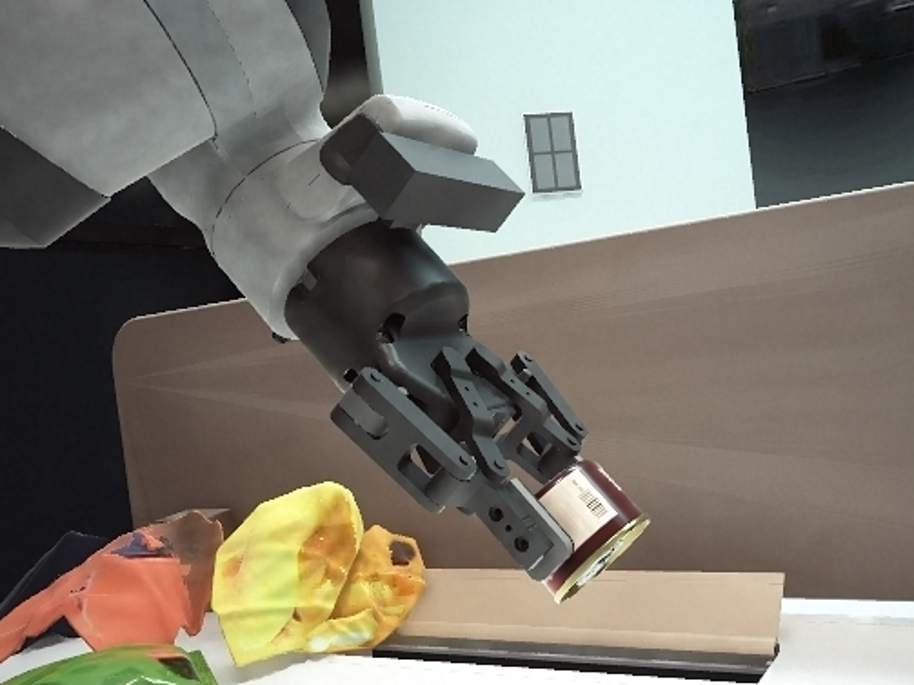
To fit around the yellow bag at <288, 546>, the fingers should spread nineteen centimetres.
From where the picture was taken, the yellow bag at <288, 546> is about eighty centimetres away.
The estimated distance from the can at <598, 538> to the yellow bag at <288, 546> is fifty-one centimetres.
